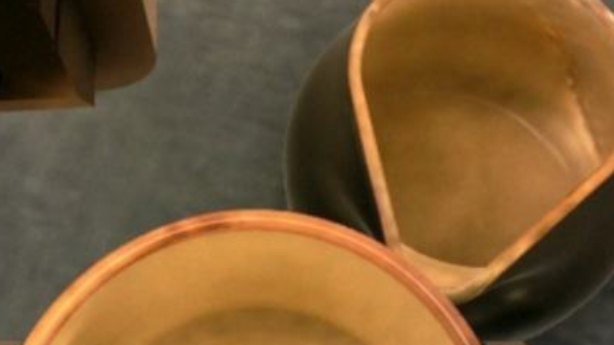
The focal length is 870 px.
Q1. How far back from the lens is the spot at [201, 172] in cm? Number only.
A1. 24.6

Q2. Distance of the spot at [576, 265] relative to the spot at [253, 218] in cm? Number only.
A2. 10.4

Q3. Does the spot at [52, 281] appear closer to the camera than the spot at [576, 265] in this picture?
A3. nope

